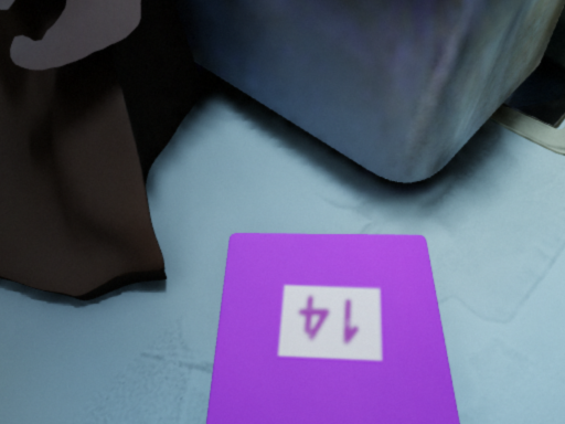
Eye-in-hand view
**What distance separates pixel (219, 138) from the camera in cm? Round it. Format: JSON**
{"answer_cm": 21}

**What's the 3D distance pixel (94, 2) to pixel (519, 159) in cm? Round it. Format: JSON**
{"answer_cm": 16}

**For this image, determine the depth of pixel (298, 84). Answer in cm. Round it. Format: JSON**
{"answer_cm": 17}

